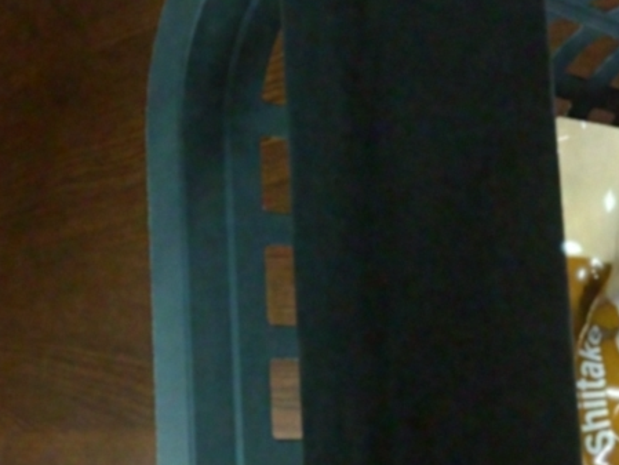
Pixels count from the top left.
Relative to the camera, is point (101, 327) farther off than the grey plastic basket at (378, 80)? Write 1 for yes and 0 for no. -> 1
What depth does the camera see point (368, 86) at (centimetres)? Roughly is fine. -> It's 8 cm away.
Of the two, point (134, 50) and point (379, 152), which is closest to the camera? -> That's point (379, 152).
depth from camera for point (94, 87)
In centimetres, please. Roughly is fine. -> 94 cm.
